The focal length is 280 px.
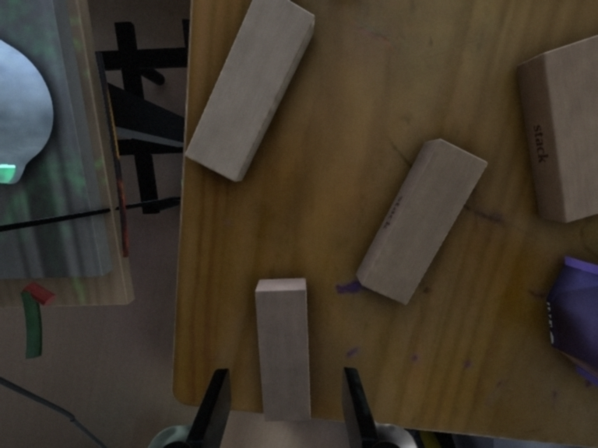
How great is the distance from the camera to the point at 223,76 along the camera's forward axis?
0.115 meters

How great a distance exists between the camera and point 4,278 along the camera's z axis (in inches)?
15.15

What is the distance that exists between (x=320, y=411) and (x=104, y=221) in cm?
38.8

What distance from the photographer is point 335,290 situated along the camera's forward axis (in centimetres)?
14.9

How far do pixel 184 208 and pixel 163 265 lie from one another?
3.888ft

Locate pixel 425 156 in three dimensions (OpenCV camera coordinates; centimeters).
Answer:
(5.8, -3.1, 12.6)

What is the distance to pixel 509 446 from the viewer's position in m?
0.628

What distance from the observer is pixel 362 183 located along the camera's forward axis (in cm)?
13.8

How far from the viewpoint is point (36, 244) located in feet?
1.232

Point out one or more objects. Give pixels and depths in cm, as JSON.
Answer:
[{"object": "plain wooden block", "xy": [268, 37], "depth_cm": 11.2}]

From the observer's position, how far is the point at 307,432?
1345 millimetres

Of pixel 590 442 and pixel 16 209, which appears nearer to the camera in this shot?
pixel 590 442

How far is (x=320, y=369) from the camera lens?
15.8 centimetres

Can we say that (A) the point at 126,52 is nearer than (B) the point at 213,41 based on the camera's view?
No

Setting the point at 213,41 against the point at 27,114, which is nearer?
the point at 213,41

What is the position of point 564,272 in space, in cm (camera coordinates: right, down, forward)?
(13.9, 2.5, 14.5)

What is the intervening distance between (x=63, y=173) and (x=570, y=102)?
18.99 inches

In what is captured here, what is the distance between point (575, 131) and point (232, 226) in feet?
0.528
